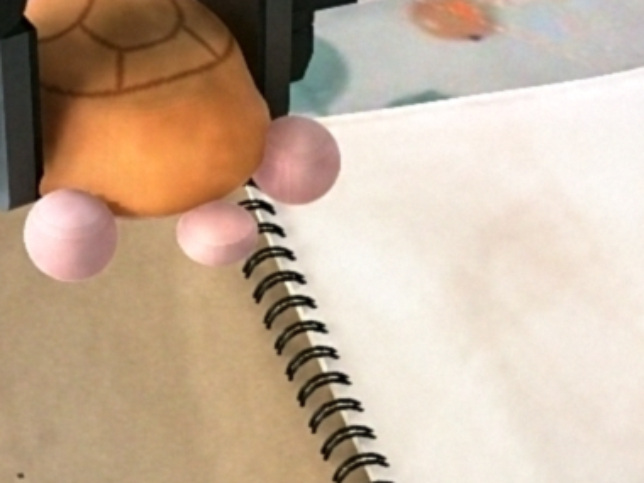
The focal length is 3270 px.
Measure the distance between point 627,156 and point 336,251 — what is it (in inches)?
3.11

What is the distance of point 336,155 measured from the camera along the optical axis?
21.92 inches

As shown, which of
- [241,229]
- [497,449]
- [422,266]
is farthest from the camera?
[422,266]

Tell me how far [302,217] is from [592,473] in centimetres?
10.1

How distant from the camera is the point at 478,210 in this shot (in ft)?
2.414

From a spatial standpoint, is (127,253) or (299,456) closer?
(299,456)

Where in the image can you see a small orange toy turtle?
(194, 112)

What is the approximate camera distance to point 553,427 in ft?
2.221

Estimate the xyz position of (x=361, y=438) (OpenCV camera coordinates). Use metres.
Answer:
(0.008, 0.040, 0.674)

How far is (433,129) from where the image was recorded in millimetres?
761

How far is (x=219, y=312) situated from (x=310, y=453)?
48 mm

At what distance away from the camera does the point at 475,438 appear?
0.673 metres

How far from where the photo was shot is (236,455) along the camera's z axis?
675mm

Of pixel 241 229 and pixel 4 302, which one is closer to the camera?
pixel 241 229

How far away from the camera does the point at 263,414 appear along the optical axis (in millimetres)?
684

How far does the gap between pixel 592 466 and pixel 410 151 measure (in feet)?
0.370

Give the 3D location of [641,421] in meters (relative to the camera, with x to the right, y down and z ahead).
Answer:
(0.067, 0.038, 0.683)

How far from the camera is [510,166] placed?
2.462 ft
